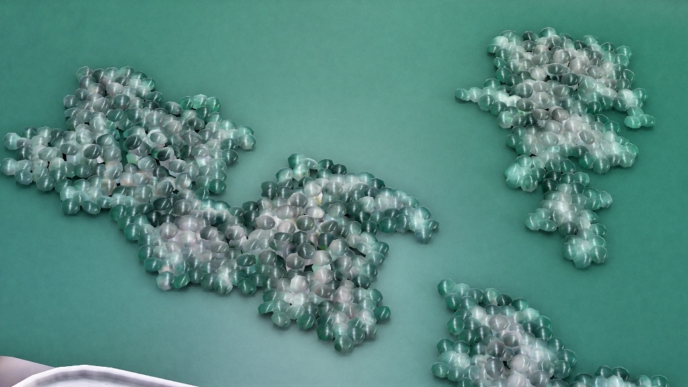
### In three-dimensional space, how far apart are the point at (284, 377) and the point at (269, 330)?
~13 millimetres

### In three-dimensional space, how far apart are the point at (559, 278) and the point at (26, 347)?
~113 millimetres

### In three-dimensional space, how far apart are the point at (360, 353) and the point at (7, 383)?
~76 millimetres

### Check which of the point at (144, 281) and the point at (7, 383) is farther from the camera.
The point at (144, 281)

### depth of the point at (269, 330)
~365 millimetres

